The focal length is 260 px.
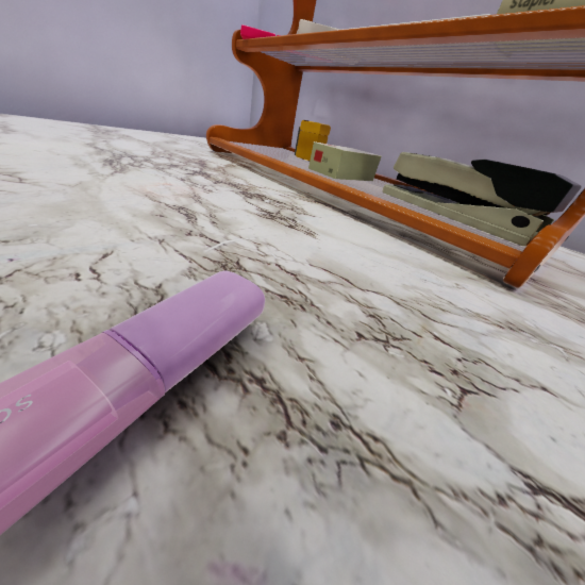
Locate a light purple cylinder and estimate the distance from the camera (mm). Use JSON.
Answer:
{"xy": [194, 333], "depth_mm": 70}

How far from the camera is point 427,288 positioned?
0.165m

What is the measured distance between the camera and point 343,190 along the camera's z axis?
0.268 metres

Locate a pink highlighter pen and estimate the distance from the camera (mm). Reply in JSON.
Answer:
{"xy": [24, 446], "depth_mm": 43}

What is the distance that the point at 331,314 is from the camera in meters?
0.122

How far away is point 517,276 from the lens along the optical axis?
0.597 feet

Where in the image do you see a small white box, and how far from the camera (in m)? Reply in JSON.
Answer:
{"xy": [347, 164], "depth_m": 0.328}

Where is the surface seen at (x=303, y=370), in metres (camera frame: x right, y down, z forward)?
(0.004, 0.028, 0.091)

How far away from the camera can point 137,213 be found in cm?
17.5

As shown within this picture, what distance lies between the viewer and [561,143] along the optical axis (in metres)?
0.347

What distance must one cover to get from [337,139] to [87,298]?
596 millimetres

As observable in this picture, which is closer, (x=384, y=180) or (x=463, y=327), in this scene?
(x=463, y=327)

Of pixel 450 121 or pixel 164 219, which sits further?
pixel 450 121

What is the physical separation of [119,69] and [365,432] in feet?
2.415

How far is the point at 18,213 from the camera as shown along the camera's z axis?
0.470ft

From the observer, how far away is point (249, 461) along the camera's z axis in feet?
0.210

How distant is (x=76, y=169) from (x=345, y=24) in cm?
55.7

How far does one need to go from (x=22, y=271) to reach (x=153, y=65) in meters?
0.656

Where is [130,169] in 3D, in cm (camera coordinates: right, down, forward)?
(-17.2, -12.8, 26.3)
